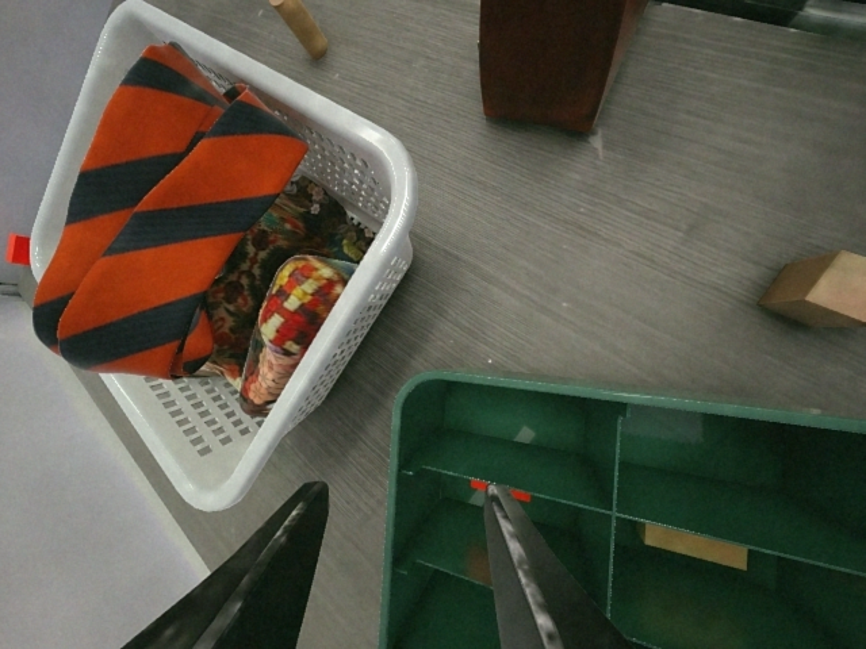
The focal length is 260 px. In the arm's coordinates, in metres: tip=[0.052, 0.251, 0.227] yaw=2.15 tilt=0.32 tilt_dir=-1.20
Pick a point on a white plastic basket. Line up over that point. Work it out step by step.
White plastic basket: at (318, 375)
Spot straight below the gripper: (477, 401)
Gap right in the image ≈ -0.075 m
Gap up in the image ≈ 0.035 m
Image right, in the arm's axes = (cos(yaw), sin(yaw)) = (cos(2.15), sin(2.15)) = (-0.547, 0.837)
Image up, in the arm's axes = (-sin(yaw), cos(yaw)) = (-0.837, -0.547)
Move = gap right × image right + gap up × image up = -0.075 × (-0.547, 0.837) + 0.035 × (-0.837, -0.547) = (0.012, -0.082) m
New position = tip + move = (0.052, 0.251) + (0.012, -0.082) = (0.064, 0.169) m
Distance to move = √(0.012² + (-0.082)²) = 0.083 m
Lined up already (within 0.02 m)? 0.083 ≥ 0.02, so no
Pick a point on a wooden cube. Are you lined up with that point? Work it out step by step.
Wooden cube: at (804, 291)
Spot straight below the gripper: (477, 401)
Gap right in the image ≈ 0.180 m
Gap up in the image ≈ 0.082 m
Image right, in the arm's axes = (cos(yaw), sin(yaw)) = (cos(2.15), sin(2.15)) = (-0.547, 0.837)
Image up, in the arm's axes = (-sin(yaw), cos(yaw)) = (-0.837, -0.547)
Move = gap right × image right + gap up × image up = 0.180 × (-0.547, 0.837) + 0.082 × (-0.837, -0.547) = (-0.167, 0.106) m
New position = tip + move = (0.052, 0.251) + (-0.167, 0.106) = (-0.115, 0.357) m
Distance to move = √((-0.167)² + 0.106²) = 0.198 m
Lined up (within 0.02 m)? 0.198 ≥ 0.02, so no
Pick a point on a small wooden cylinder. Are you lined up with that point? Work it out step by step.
Small wooden cylinder: at (297, 12)
Spot straight below the gripper: (477, 401)
Gap right in the image ≈ -0.163 m
Gap up in the image ≈ 0.359 m
Image right, in the arm's axes = (cos(yaw), sin(yaw)) = (cos(2.15), sin(2.15)) = (-0.547, 0.837)
Image up, in the arm's axes = (-sin(yaw), cos(yaw)) = (-0.837, -0.547)
Move = gap right × image right + gap up × image up = -0.163 × (-0.547, 0.837) + 0.359 × (-0.837, -0.547) = (-0.211, -0.333) m
New position = tip + move = (0.052, 0.251) + (-0.211, -0.333) = (-0.159, -0.082) m
Distance to move = √((-0.211)² + (-0.333)²) = 0.394 m
Lined up (within 0.02 m)? 0.394 ≥ 0.02, so no
